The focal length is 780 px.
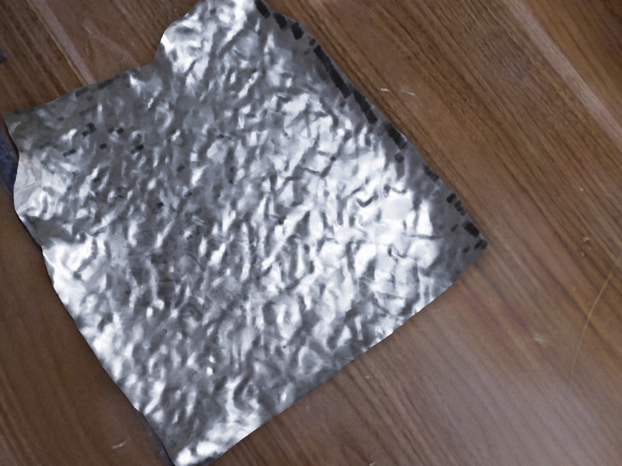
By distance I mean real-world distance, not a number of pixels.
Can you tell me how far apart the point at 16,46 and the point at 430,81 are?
29.5 centimetres

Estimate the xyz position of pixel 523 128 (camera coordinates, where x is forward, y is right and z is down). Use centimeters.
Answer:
(52.5, 14.3, -7.0)

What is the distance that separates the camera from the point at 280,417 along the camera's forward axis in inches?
19.22

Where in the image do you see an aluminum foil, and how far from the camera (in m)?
(299, 227), 0.515 m

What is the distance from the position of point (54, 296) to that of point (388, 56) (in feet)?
0.914

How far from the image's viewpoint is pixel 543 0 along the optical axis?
21.54 inches

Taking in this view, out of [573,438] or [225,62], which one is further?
[225,62]

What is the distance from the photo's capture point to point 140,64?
0.551 metres

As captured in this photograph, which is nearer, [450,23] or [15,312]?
[15,312]

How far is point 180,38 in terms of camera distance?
0.546 m

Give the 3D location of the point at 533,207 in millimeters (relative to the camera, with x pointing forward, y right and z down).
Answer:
(512, 146, -17)

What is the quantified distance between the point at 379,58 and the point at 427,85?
0.038 metres

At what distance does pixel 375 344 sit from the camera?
0.496 m

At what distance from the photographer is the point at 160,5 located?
1.841ft

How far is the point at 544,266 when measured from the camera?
1.649ft

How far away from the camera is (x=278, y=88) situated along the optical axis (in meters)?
0.539

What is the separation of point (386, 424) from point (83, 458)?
0.190m

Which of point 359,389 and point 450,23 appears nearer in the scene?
point 359,389
